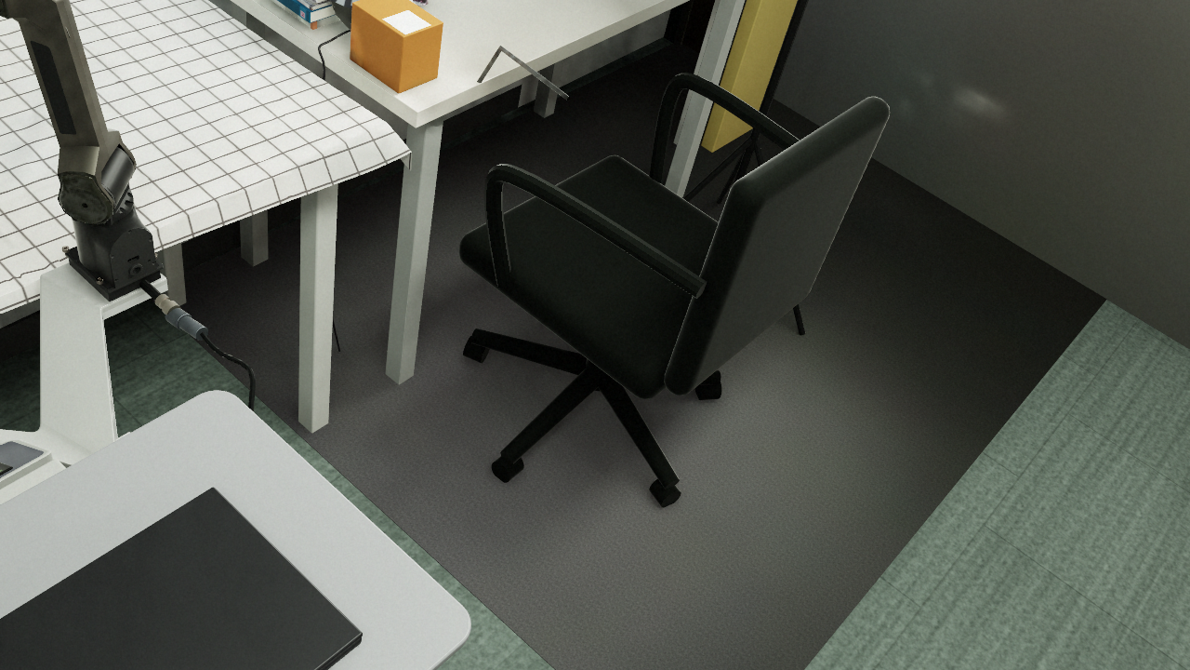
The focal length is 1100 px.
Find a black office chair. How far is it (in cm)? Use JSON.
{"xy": [591, 234], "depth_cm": 214.7}
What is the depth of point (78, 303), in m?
1.36
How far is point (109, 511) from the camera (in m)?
1.11
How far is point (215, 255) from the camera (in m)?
2.54
